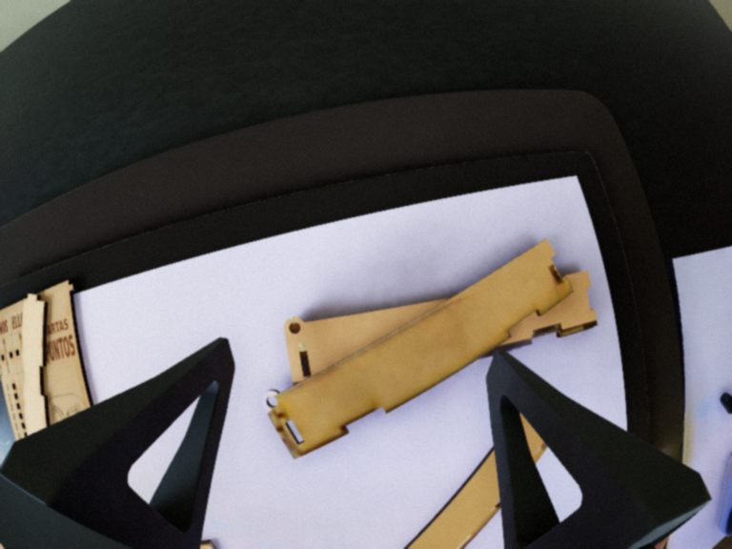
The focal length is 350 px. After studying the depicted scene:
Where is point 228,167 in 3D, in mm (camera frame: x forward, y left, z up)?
(157, 68, 53)

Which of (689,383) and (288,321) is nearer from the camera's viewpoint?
(288,321)

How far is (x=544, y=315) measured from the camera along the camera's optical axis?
132 mm

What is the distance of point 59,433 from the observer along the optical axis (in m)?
0.044

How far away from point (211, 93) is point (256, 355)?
163 mm

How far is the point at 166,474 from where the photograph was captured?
0.080m

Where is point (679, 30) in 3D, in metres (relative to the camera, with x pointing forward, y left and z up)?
(0.222, -0.374, 0.291)

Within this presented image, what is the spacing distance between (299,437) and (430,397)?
55mm

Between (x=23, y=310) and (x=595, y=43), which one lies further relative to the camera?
(x=595, y=43)

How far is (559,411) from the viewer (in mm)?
67

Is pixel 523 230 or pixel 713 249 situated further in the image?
pixel 713 249

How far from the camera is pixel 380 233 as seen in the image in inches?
5.59

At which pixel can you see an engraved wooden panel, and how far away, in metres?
[72, 391], 0.124 metres

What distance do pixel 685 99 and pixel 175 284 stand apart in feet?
1.398

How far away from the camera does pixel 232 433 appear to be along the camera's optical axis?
12.8 centimetres

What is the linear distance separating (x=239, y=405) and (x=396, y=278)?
8.3cm

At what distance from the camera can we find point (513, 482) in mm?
83

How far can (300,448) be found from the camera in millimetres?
120
